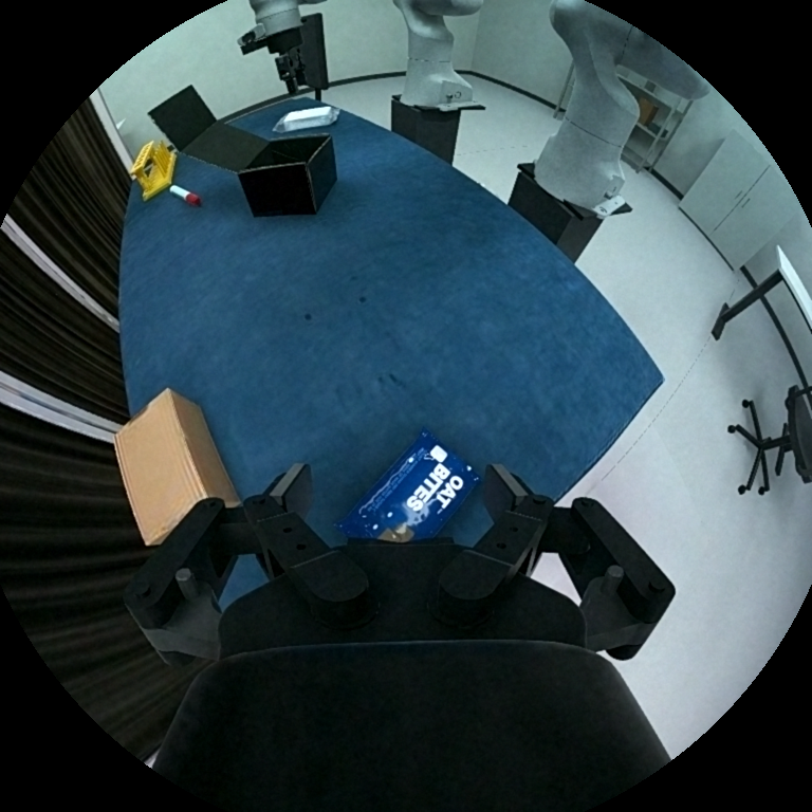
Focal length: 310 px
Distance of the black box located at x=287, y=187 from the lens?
0.305 m
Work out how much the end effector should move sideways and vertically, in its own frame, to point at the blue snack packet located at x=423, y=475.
right by 0.021 m, then down by 0.035 m
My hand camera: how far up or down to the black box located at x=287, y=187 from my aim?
up by 0.285 m
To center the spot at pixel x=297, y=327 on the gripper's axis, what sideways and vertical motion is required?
left by 0.104 m, then up by 0.089 m
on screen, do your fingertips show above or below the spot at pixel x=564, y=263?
below
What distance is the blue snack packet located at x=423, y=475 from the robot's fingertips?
0.091 m
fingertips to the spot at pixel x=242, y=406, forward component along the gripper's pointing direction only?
0.134 m
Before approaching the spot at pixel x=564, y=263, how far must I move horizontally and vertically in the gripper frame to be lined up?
right by 0.228 m, then up by 0.189 m
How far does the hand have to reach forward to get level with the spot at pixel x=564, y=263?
0.230 m
